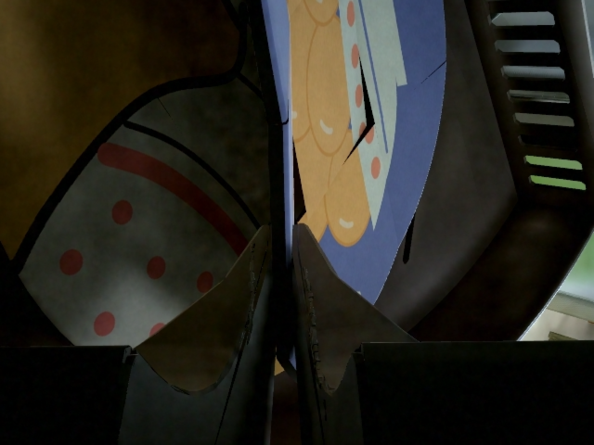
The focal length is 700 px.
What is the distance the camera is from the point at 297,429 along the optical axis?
21.1 cm

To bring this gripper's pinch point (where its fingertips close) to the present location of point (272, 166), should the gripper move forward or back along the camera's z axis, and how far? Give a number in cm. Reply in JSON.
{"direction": "back", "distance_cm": 3.1}

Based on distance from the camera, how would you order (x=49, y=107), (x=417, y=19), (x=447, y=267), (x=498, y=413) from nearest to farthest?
(x=498, y=413), (x=49, y=107), (x=417, y=19), (x=447, y=267)

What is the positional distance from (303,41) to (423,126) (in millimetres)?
86

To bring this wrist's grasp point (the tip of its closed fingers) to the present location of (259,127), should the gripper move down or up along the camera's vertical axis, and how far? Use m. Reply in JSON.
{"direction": "up", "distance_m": 0.025}

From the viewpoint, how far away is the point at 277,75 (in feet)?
0.360

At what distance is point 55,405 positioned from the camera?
3.5 centimetres

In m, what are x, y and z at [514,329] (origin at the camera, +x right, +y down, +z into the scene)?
(0.082, 0.040, 0.263)

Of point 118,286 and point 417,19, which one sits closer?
point 118,286

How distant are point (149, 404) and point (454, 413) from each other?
0.057ft

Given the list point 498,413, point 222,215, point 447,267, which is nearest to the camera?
point 498,413

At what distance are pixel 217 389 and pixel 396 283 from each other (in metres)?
0.199

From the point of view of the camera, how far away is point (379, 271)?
230mm

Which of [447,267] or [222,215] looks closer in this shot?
[222,215]

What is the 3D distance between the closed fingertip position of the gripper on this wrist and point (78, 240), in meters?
0.045

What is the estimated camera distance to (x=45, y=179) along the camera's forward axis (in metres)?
0.144

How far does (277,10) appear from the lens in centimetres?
12.5

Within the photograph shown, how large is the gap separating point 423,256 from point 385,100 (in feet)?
0.248

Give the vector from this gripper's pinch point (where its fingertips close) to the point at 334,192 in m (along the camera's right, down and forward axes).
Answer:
(0.014, -0.008, 0.053)

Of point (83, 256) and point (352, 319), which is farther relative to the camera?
point (83, 256)

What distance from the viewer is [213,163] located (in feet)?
0.586

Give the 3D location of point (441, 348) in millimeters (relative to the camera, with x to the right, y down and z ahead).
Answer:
(7, 6, 35)

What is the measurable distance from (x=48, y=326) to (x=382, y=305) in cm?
13.3

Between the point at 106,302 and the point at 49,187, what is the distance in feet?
0.098

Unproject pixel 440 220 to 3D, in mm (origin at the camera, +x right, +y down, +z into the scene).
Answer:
(57, -1, 277)

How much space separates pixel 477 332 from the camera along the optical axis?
0.266 meters

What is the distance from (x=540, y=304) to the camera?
273mm
